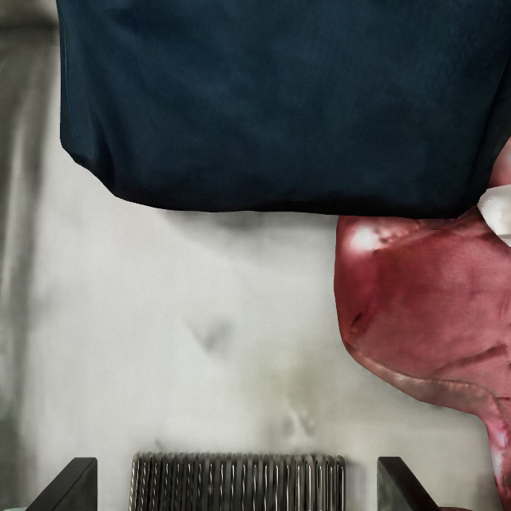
1. The surface at 88,374 is on the left or the right of the end effector?
Horizontally, the surface at 88,374 is offset from the gripper to the left.
2. How far should the end effector advance along its axis to be level with the surface at 173,487 in cm?
The remaining forward travel before the fingers are even with the surface at 173,487 is 2.8 centimeters.
3. In order to align with the surface at 321,275, should the arm translate left or right?
To center on the surface at 321,275, the arm must translate right.
4. Tell me if the tool tip is pointed at the surface at 173,487 with no more than 2 centimeters of miss.
No
5. In the gripper's own frame, where vertically is the surface at 88,374 compared with the gripper's line of pointing in cm?
The TCP, moving up or down in the tool frame to center on the surface at 88,374, needs to go 2.4 centimeters up.
6. how far away is the surface at 88,374 from the camera in this shot
Give it in cm.
The surface at 88,374 lies at roughly 19.9 centimeters from the camera.
